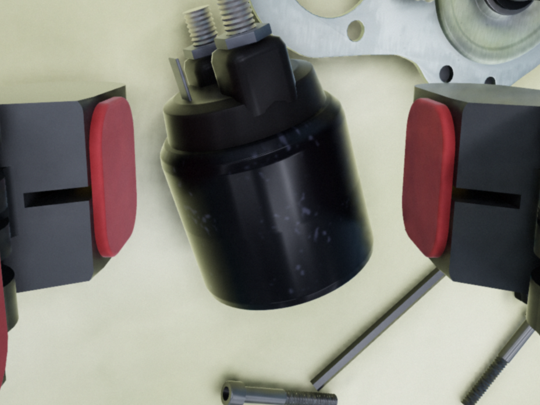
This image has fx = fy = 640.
Checking: how far is the black solenoid at (272, 111) from my camera right now?
15.4 centimetres
Guess how far the surface at (359, 110) is from the lens.
21.7 centimetres
Please tell me the depth of the long bolt at (518, 343) as seen from the camera.
27.0 centimetres
Which one is more distant from the lens: the surface at (77, 331) or the surface at (21, 148)?
the surface at (77, 331)
Please tell me the depth of the surface at (72, 68) as seen from the camera.
17.9 centimetres
how about the surface at (164, 67), is it farther than 9.6 centimetres from the camera
Answer yes or no.
yes
Depth check: which is nearer the camera, the surface at (130, 361) or the surface at (350, 172)?
the surface at (350, 172)
